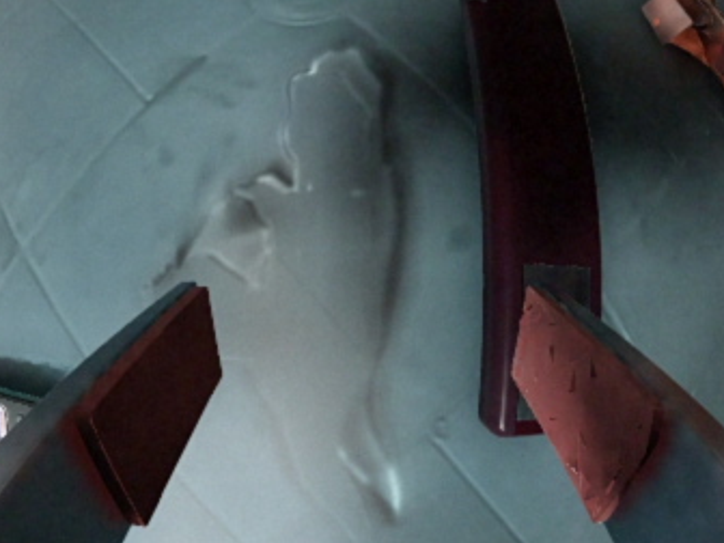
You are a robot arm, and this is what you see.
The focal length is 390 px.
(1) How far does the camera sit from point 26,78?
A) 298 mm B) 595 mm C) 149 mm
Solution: C
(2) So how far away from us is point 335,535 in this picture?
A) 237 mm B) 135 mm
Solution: B
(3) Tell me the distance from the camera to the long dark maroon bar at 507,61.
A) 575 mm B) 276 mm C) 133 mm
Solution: C
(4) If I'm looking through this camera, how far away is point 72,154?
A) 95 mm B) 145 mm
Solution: B
